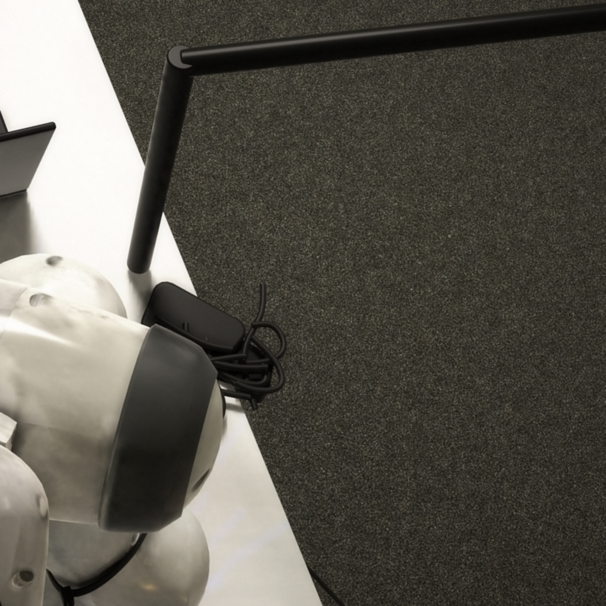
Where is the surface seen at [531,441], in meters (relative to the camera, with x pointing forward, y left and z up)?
(2.324, -0.389, -0.235)

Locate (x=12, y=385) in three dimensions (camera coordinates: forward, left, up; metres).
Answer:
(0.621, 0.132, -0.038)

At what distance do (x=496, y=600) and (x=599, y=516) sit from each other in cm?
24.1

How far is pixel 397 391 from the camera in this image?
231.1 cm

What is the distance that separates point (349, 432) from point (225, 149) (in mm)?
564

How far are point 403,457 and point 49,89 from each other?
3.231ft

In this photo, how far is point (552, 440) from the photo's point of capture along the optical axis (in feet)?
7.650

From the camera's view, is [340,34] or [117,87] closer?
[340,34]

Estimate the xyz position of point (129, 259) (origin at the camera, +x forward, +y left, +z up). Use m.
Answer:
(1.444, 0.183, 0.046)

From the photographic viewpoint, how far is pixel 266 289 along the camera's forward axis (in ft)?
7.682

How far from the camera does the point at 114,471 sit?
0.627 m

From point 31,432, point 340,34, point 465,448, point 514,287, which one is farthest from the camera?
point 514,287

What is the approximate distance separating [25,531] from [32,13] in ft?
3.672

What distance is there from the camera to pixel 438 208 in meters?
2.478

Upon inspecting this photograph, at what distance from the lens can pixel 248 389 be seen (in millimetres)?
1425

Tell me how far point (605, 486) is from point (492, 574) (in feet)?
0.872

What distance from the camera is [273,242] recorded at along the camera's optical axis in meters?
2.382

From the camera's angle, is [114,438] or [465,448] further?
[465,448]

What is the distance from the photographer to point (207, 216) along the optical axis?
2.376m

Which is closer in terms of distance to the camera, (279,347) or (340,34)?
(340,34)

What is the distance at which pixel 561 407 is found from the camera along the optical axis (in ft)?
7.747

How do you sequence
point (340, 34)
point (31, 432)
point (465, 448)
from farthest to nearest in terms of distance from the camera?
point (465, 448)
point (340, 34)
point (31, 432)

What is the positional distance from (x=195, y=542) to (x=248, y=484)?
446 mm
